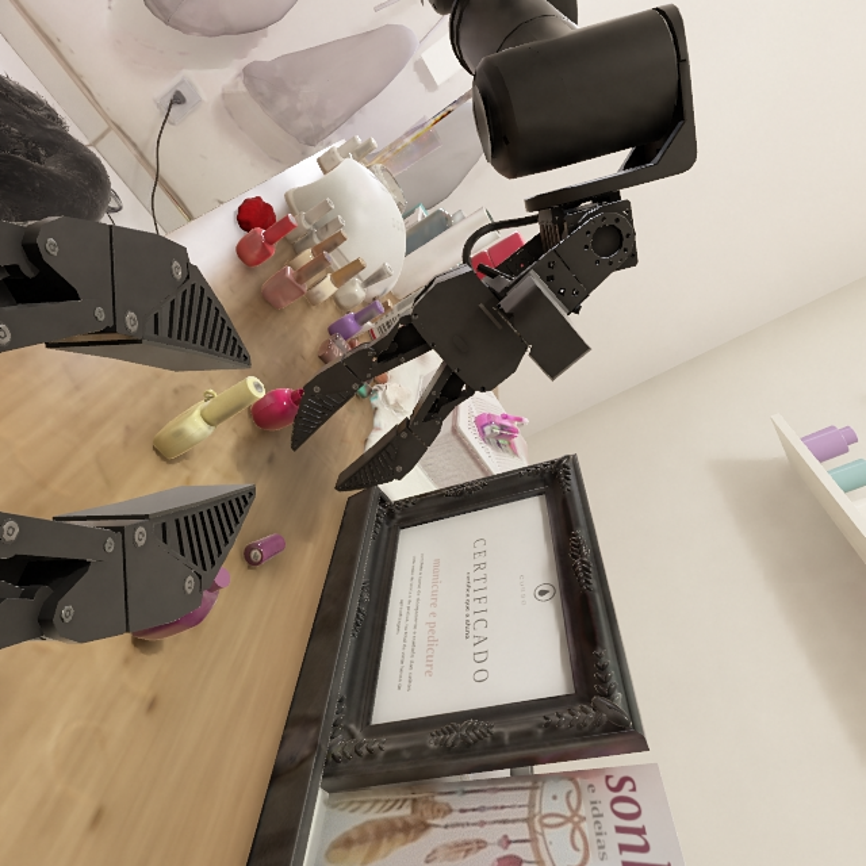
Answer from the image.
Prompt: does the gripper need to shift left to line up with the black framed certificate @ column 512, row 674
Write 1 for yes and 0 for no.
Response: 0

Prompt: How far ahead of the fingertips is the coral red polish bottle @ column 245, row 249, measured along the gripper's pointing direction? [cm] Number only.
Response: 38.2

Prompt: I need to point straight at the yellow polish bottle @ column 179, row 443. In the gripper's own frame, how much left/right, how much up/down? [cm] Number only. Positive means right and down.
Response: -10.6, 1.3

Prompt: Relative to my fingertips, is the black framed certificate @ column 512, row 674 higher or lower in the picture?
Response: lower

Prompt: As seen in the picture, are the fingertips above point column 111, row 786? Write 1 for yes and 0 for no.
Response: 1

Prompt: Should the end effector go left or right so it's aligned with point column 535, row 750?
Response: right

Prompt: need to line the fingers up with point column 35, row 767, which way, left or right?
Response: left

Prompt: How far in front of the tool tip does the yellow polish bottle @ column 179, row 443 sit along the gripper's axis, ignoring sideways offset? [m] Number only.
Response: 0.176

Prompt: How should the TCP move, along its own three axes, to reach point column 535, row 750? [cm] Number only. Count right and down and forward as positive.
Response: 12.4, 18.2, 12.6

